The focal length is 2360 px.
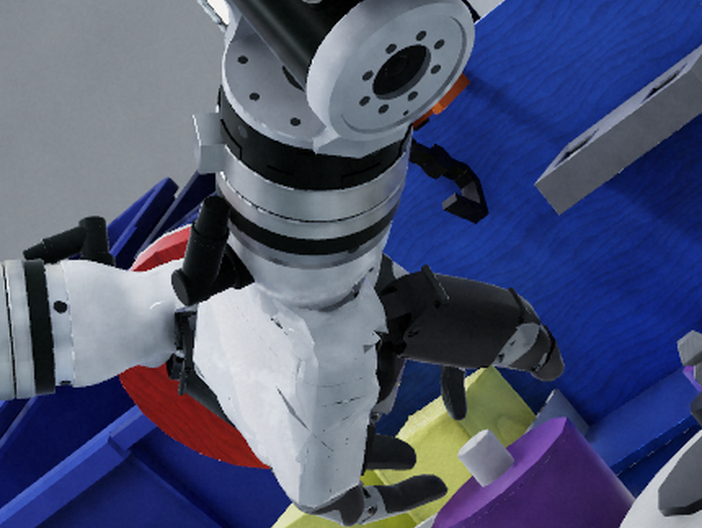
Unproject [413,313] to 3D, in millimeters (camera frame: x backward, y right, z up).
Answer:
(-764, 20, -16)

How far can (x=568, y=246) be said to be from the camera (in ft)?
3.631

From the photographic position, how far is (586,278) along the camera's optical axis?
1.110m

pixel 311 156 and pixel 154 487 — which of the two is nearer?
pixel 311 156

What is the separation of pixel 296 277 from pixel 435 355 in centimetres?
8.6

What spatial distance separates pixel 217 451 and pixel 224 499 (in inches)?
11.79

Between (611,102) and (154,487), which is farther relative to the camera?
(154,487)

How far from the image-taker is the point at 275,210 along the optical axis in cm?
69.3

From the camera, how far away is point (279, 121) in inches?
26.42

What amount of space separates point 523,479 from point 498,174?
0.217 meters

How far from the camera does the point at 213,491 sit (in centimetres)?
148.6

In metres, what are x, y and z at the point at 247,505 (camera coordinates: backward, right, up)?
(-1.487, -0.065, -0.152)

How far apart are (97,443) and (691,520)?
2.255 feet

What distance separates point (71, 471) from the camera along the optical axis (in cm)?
147.5

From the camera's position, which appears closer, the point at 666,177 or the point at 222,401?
the point at 222,401

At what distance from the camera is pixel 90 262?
99.8cm

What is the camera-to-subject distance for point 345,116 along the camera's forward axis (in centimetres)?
64.1
